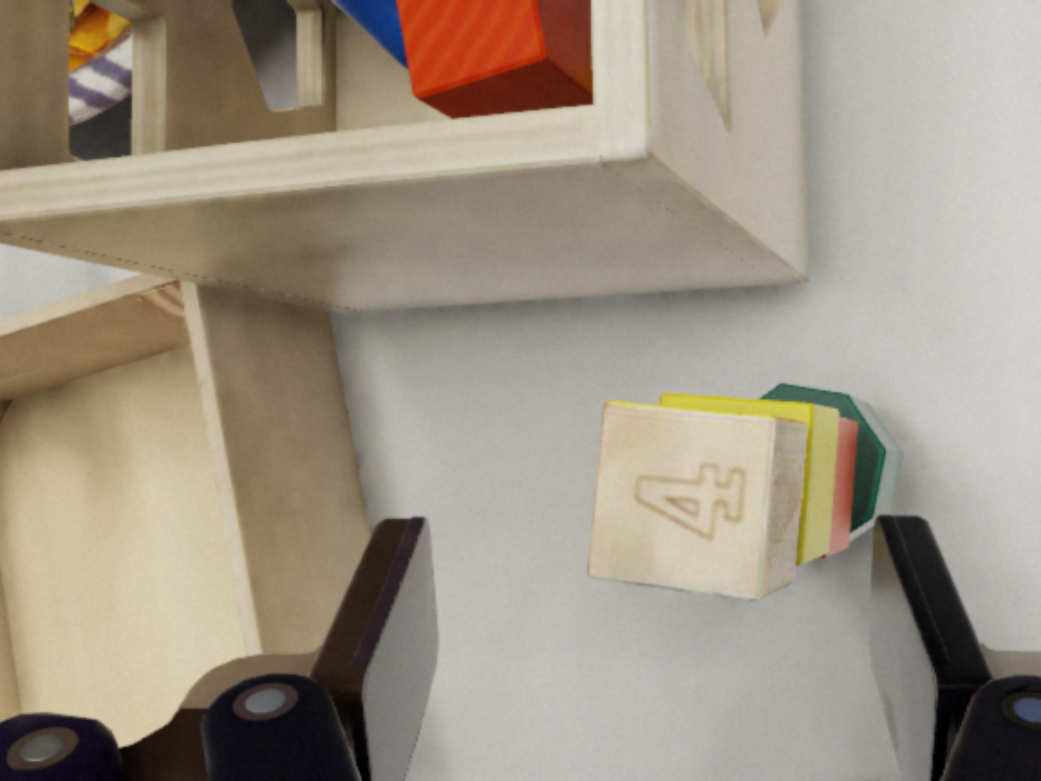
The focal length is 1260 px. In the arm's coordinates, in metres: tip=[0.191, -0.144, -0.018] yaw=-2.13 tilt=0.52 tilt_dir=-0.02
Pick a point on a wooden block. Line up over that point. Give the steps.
Wooden block: pixel (741, 514)
Spot straight below the gripper: (718, 551)
Offset right in the image ≈ 0.004 m
Offset up in the image ≈ 0.006 m
Image right, in the arm's axes = (cos(yaw), sin(yaw)) = (cos(-2.13), sin(-2.13)) = (-0.531, -0.848)
Image up, in the arm's axes = (-sin(yaw), cos(yaw)) = (0.848, -0.531)
Move = offset right · image right + offset up · image up = 0.004 · (-0.531, -0.848) + 0.006 · (0.848, -0.531) = (0.003, -0.007) m
New position = tip + move = (0.191, -0.144) + (0.003, -0.007) = (0.194, -0.151) m
Distance to move = √(0.003² + (-0.007)²) = 0.008 m
Lined up already (within 0.02 m)? 0.008 < 0.02, so yes
